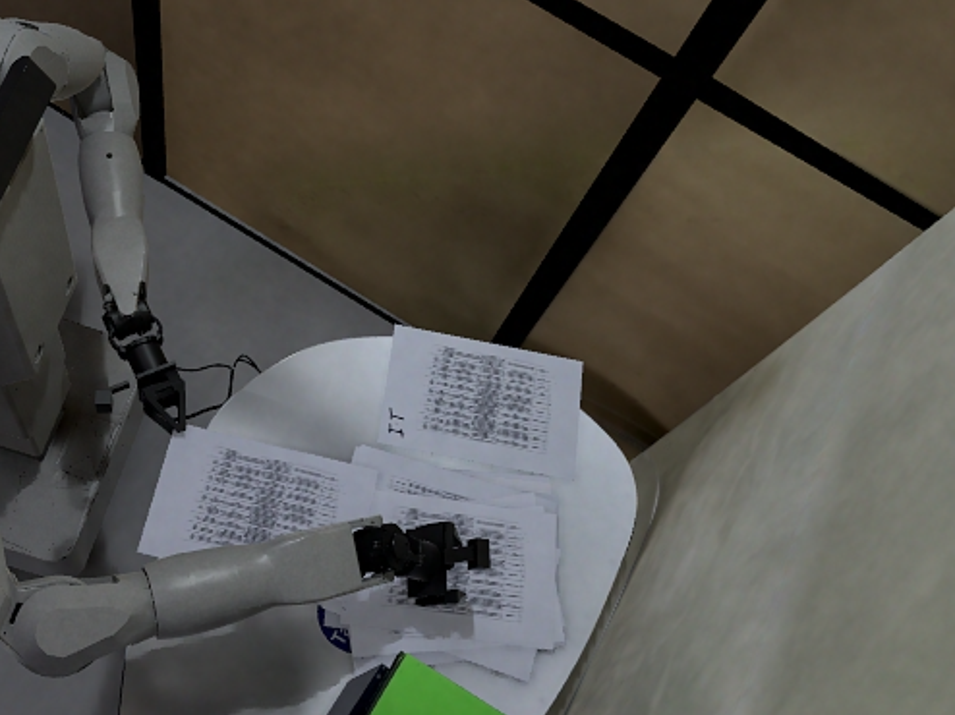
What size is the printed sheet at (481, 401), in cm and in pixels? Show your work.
Real span ≈ 32.6 cm
Edges: (387, 383), (577, 420)
Span in the image = √((577 - 387)² + (420 - 383)²) = 194 px
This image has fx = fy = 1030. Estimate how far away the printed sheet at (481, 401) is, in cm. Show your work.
Distance from the camera = focal length · real span / span in the image = 1030 · 32.6 / 194 = 173.1 cm
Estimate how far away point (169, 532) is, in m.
1.565
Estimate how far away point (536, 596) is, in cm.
159.7
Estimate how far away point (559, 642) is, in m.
1.582
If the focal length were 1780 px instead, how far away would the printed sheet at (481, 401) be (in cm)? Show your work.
Distance from the camera = focal length · real span / span in the image = 1780 · 32.6 / 194 = 299.1 cm
